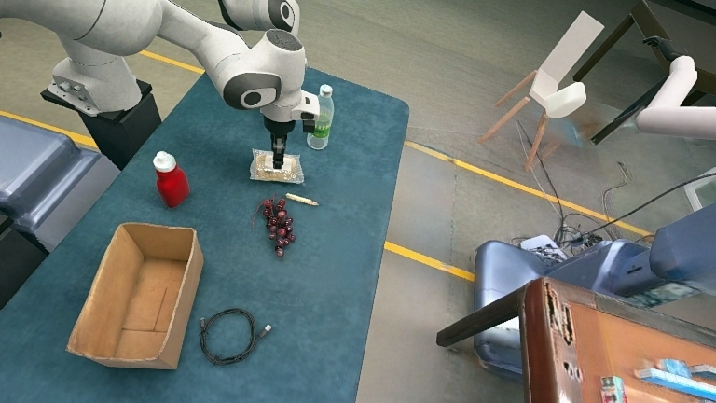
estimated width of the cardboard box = 18.7cm
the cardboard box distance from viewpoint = 67.0cm
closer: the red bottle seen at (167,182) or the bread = the red bottle
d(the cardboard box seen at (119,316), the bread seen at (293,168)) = 51.2cm
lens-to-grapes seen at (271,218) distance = 85.0cm
